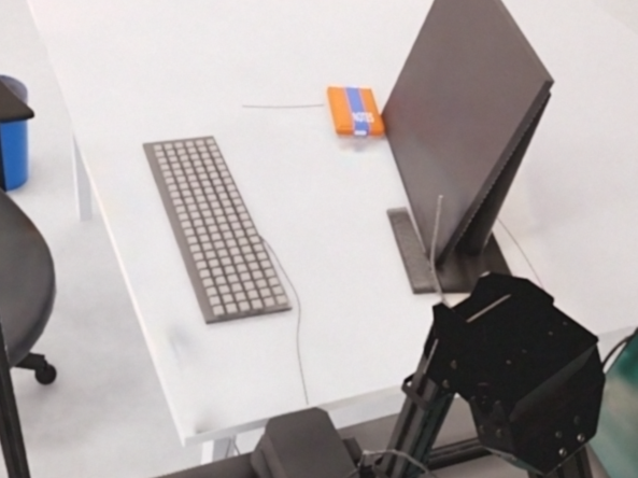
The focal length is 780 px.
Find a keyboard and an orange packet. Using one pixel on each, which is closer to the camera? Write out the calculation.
Keyboard: at (229, 282), depth ~ 117.4 cm
Orange packet: at (359, 109), depth ~ 151.0 cm
Depths: 117.4 < 151.0
Closer to the camera: keyboard
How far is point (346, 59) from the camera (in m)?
1.684
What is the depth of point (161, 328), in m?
1.116
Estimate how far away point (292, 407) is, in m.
1.038
